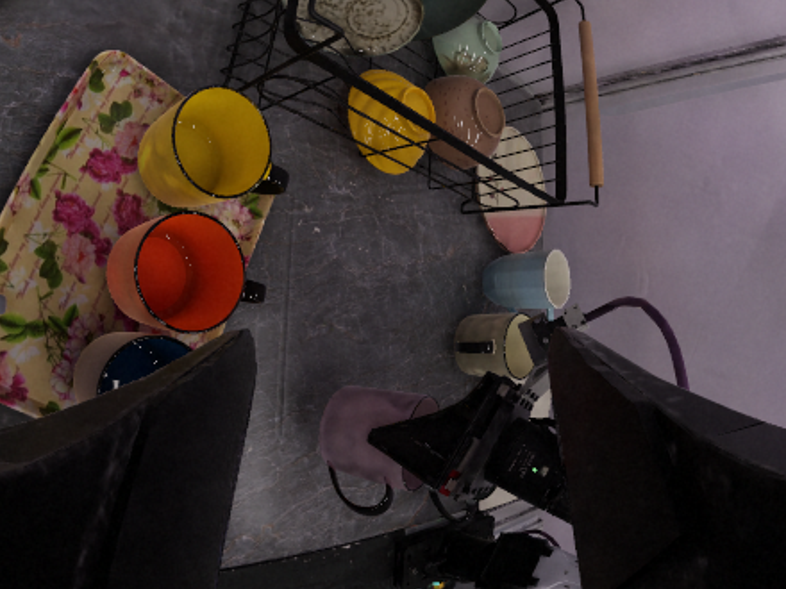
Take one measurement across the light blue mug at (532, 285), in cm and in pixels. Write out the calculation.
Real span ≈ 12.7 cm
Endpoints: (482, 285), (569, 285)
Apparent span = 569 − 482 = 87 px
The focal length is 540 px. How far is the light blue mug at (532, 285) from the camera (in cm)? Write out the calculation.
Depth = focal length × real span / apparent span = 540 × 12.7 / 87 = 78.8 cm
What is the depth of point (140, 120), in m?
0.42
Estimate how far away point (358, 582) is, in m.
0.54
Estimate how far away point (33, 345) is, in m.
0.34
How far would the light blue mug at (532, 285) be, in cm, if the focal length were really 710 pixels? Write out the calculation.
Depth = focal length × real span / apparent span = 710 × 12.7 / 87 = 103.6 cm
